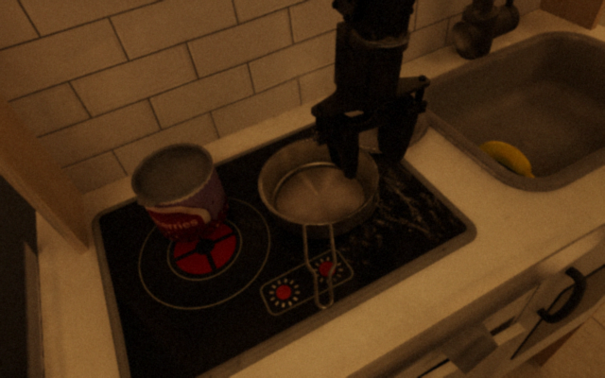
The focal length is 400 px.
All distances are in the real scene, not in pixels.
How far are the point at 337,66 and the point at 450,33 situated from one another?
0.254 meters

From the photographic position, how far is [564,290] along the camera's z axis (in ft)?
1.348

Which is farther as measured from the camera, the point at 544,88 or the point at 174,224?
the point at 544,88

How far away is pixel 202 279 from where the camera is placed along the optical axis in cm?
31.2

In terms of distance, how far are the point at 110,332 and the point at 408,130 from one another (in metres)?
0.272

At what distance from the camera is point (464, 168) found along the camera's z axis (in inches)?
14.25

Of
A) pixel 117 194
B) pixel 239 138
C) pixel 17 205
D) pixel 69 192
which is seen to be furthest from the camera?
pixel 17 205

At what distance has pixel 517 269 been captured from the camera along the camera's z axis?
292mm

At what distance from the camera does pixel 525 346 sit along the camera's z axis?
528 millimetres

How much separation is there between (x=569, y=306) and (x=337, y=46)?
0.316 metres

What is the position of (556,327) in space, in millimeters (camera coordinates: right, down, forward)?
(345, 188, 550)

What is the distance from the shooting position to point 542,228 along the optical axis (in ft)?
1.025

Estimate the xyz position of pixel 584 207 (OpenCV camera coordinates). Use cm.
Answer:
(22.4, 1.5, 32.1)

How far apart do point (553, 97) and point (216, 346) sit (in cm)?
50.1

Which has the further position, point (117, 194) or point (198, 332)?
point (117, 194)

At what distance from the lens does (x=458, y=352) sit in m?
0.306

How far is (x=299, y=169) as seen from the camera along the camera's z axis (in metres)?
0.376
